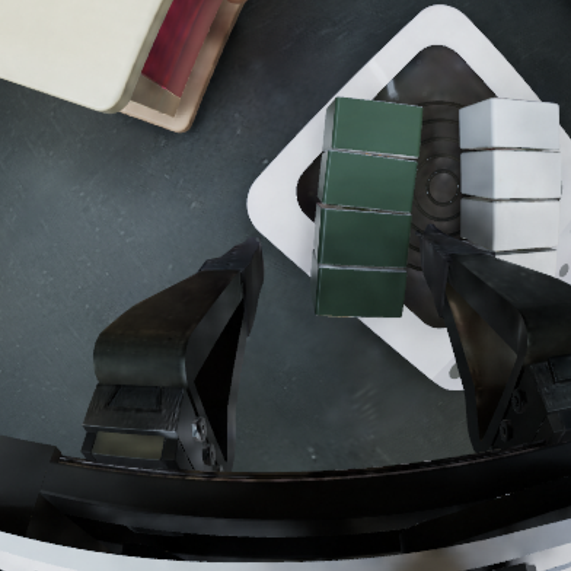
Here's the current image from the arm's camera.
Measured in 3D, the distance from the white sushi slice located at column 501, row 227 to the green sushi roll block located at column 361, row 289 is 66 mm.
The image puts the white sushi slice located at column 501, row 227 at a depth of 164 mm.
Of pixel column 292, row 121 and pixel column 402, row 258, the shallower in depth is pixel column 402, row 258.
The green sushi roll block located at column 361, row 289 has a depth from the camera of 170 mm.
